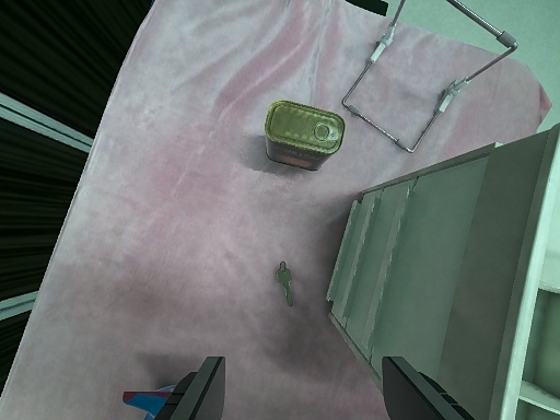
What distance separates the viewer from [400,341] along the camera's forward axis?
169 millimetres

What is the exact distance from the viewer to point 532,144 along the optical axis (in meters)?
0.118

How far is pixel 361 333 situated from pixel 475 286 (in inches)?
5.50

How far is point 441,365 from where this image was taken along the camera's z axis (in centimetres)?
12.7

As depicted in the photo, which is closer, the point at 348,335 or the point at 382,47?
the point at 348,335

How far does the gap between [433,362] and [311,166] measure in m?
0.250

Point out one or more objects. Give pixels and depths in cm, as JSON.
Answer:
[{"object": "meat can", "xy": [291, 133], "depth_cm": 24.8}, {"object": "keys", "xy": [284, 275], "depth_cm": 30.7}, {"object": "grey metal rod stand", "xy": [491, 28], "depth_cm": 24.6}]

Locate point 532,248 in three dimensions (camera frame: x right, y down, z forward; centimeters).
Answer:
(12.5, 1.9, 10.0)

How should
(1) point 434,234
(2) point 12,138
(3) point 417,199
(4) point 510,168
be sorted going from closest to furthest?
(4) point 510,168 < (1) point 434,234 < (3) point 417,199 < (2) point 12,138

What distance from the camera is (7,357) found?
728 mm

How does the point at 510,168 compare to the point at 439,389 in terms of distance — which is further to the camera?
the point at 510,168

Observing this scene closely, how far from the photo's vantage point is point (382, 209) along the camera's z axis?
264 millimetres

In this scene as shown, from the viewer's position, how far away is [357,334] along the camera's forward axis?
0.761 feet

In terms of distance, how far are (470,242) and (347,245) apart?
0.194 m

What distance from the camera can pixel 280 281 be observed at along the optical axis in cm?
30.5

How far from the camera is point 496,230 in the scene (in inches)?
4.75

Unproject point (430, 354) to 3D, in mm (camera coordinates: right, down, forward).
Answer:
(105, 101, 142)

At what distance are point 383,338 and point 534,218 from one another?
0.487ft
